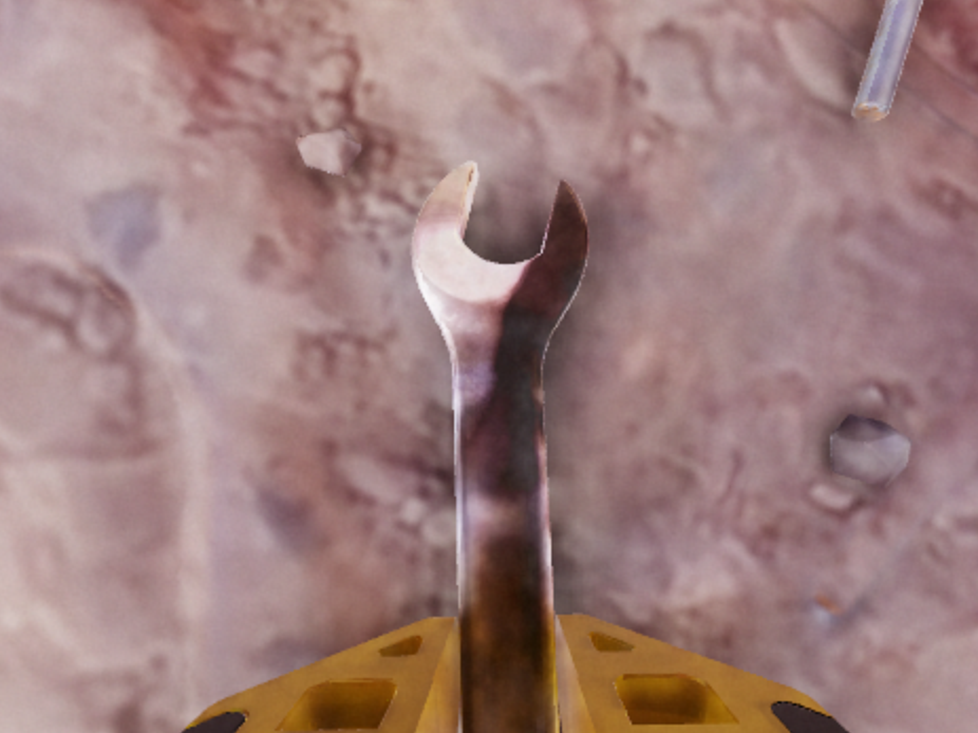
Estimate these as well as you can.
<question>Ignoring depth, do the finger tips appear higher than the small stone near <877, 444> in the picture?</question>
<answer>No.</answer>
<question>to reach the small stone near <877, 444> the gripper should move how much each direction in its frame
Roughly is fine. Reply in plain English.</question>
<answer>The hand-frame displacement from the fingertips to the small stone near <877, 444> is 6 cm right, 3 cm up and 2 cm forward.</answer>
